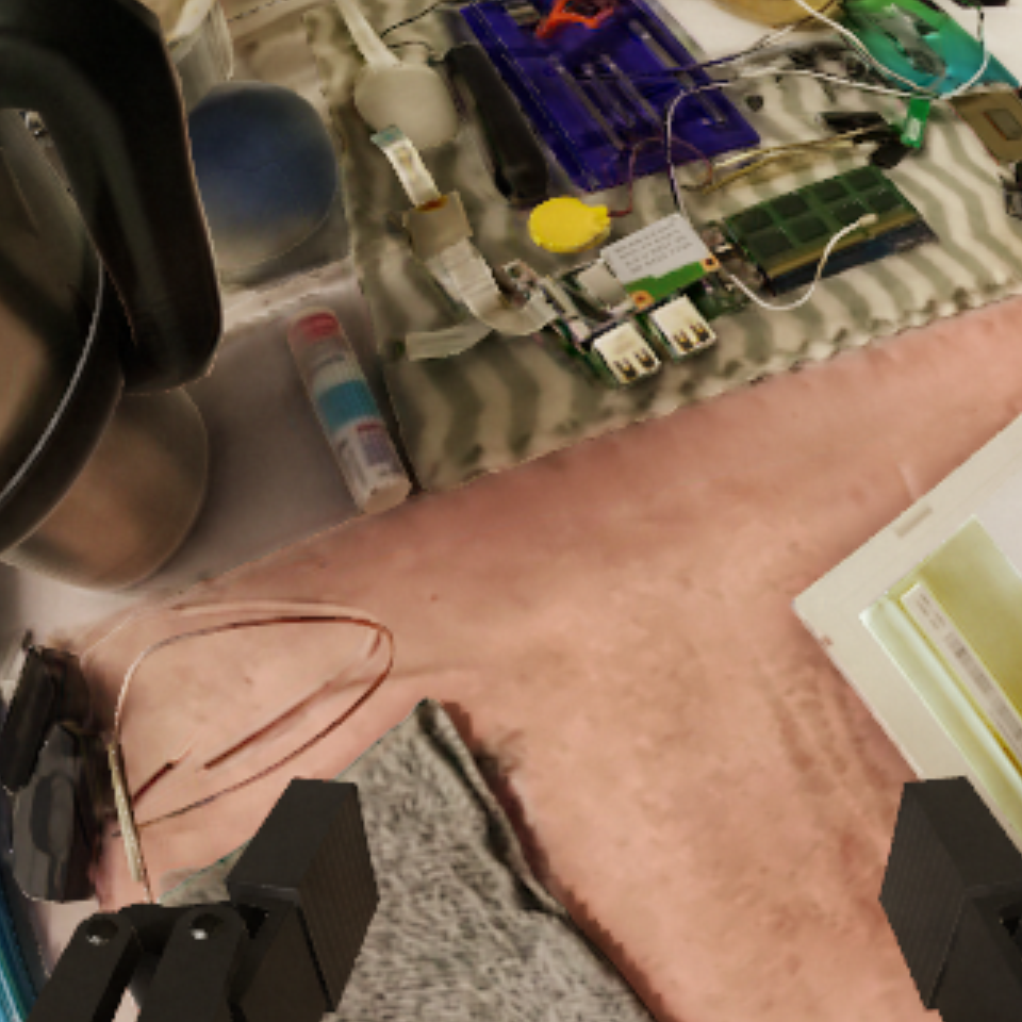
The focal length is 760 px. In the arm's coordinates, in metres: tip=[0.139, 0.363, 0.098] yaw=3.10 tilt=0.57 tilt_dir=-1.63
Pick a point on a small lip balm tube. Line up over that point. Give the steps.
Small lip balm tube: at (356, 445)
Going straight down, the gripper lands at: (618, 813)
Error right in the image ~ -0.070 m
Error up in the image ~ 0.091 m
Image right, in the arm's axes = (cos(yaw), sin(yaw)) = (cos(3.10), sin(3.10)) = (-0.999, 0.042)
Image up, in the arm's axes = (-sin(yaw), cos(yaw)) = (-0.042, -0.999)
Move = error right * image right + error up * image up = -0.070 * (-0.999, 0.042) + 0.091 * (-0.042, -0.999) = (0.066, -0.094) m
Goal = tip + move = (0.139, 0.363) + (0.066, -0.094) = (0.205, 0.269) m
Distance to move = sqrt(0.066**2 + (-0.094)**2) = 0.115 m
Lined up to begin with (within 0.02 m)? 0.115 >= 0.02, so no
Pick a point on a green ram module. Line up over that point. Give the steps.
Green ram module: at (800, 231)
Going straight down, the gripper lands at: (618, 813)
Error right in the image ~ 0.057 m
Error up in the image ~ 0.171 m
Image right, in the arm's axes = (cos(yaw), sin(yaw)) = (cos(3.10), sin(3.10)) = (-0.999, 0.042)
Image up, in the arm's axes = (-sin(yaw), cos(yaw)) = (-0.042, -0.999)
Move = error right * image right + error up * image up = 0.057 * (-0.999, 0.042) + 0.171 * (-0.042, -0.999) = (-0.064, -0.168) m
Goal = tip + move = (0.139, 0.363) + (-0.064, -0.168) = (0.075, 0.195) m
Distance to move = sqrt((-0.064)**2 + (-0.168)**2) = 0.180 m
Lined up to begin with (within 0.02 m)? 0.180 >= 0.02, so no
